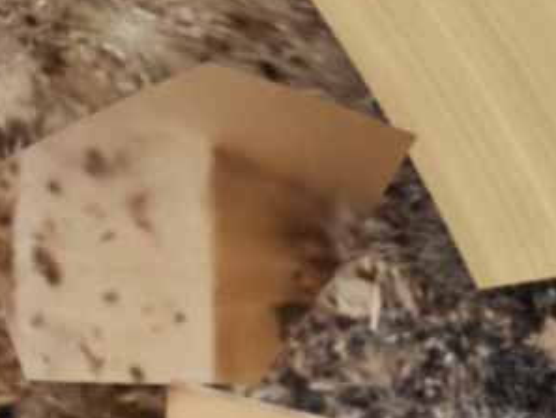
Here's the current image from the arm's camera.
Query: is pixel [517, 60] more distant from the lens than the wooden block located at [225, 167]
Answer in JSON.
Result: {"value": false}
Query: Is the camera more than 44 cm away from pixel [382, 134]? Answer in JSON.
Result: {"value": false}
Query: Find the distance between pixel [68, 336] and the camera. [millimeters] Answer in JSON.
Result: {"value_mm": 241}
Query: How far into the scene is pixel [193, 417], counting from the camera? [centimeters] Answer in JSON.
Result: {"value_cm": 9.1}
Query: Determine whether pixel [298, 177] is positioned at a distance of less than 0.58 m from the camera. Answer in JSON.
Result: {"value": true}
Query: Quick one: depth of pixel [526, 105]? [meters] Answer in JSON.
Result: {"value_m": 0.219}
